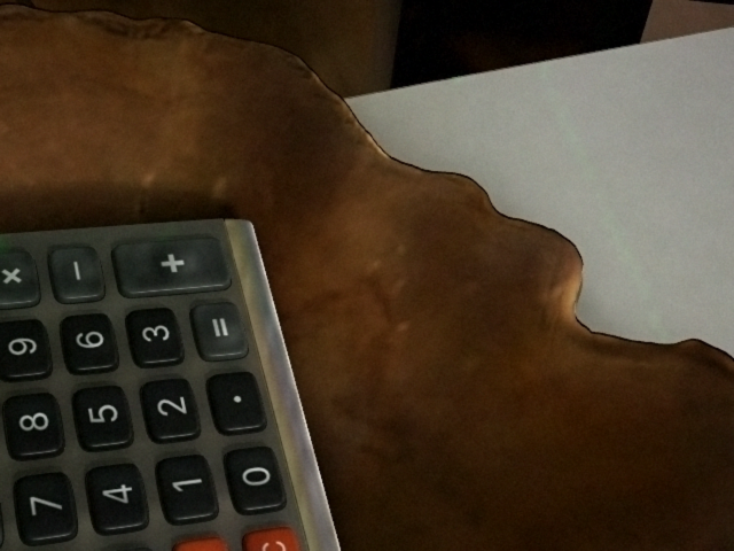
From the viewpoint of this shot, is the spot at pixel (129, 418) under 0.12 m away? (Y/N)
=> N
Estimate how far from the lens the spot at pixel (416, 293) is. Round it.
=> roughly 0.32 m
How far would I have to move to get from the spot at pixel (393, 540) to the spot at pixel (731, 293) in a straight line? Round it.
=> roughly 0.13 m
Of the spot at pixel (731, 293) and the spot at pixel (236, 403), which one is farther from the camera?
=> the spot at pixel (731, 293)
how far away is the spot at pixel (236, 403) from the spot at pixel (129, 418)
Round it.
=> roughly 0.02 m
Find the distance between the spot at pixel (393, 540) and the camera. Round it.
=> roughly 0.29 m
